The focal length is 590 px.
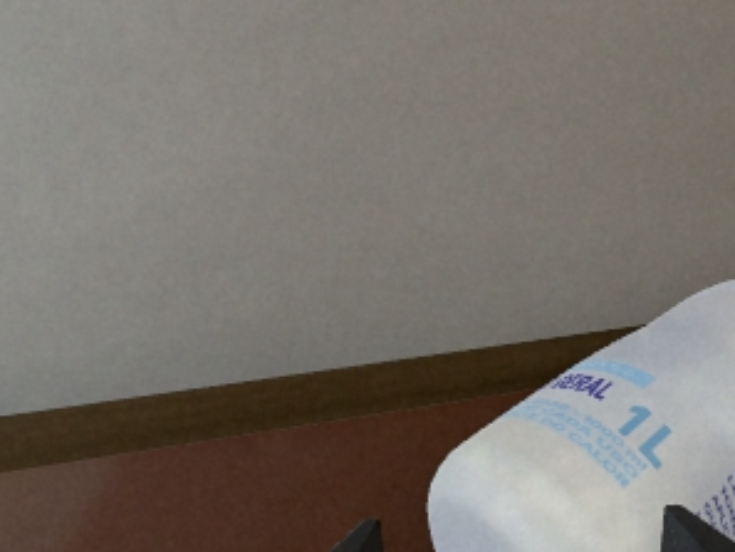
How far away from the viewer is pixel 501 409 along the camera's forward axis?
30.1cm

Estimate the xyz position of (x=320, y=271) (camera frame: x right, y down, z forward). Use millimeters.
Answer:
(-22, -3, 373)

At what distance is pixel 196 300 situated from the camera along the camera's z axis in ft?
1.285

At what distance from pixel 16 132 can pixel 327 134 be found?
6.18 inches

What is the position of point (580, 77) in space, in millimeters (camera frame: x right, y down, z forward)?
(117, -107, 299)

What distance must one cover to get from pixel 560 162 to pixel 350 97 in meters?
0.121

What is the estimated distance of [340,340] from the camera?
0.397 m

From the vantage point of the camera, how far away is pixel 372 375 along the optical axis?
1.166ft

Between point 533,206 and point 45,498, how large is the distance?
0.292 meters

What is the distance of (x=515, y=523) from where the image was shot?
150mm

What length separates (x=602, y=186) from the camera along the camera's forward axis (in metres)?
0.326

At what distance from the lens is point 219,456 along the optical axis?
0.324 m

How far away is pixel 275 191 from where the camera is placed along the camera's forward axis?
351 millimetres

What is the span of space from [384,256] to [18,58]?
203mm

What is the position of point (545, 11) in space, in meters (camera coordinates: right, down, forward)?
(0.093, -0.135, 0.286)

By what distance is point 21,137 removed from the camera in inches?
13.84
